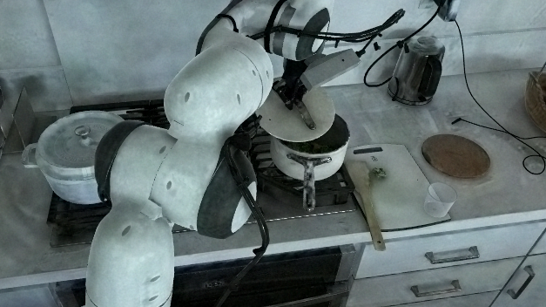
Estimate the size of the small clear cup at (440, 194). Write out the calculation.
Real size ≈ 8.7 cm
Edges: (428, 213), (448, 184)
Size in pixels = √((448 − 428)² + (213 − 184)²) = 35 px
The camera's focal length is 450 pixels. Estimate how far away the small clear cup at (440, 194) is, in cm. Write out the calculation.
Distance from the camera = focal length × real size / size in pixels = 450 × 8.7 / 35 = 111.9 cm
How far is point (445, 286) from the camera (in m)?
1.400
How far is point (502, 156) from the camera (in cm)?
131.7
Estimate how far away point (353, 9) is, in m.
1.430
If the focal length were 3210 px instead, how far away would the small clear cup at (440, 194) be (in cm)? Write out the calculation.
Distance from the camera = focal length × real size / size in pixels = 3210 × 8.7 / 35 = 797.9 cm
